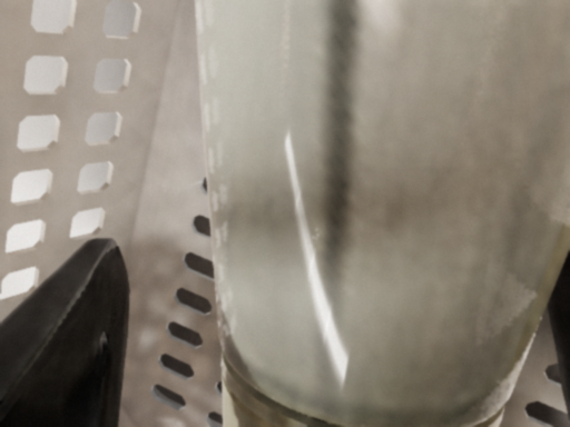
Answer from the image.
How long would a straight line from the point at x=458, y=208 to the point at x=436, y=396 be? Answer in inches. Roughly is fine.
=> 1 inch.
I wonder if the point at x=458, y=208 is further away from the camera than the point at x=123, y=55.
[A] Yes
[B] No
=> B
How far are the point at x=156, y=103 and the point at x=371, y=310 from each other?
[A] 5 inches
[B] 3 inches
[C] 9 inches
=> B
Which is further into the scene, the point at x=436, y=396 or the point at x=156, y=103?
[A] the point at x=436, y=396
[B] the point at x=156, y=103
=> B
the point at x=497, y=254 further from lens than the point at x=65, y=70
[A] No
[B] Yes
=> A
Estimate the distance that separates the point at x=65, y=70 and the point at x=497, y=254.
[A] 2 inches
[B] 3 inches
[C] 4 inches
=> B
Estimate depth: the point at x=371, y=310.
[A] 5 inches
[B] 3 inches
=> B
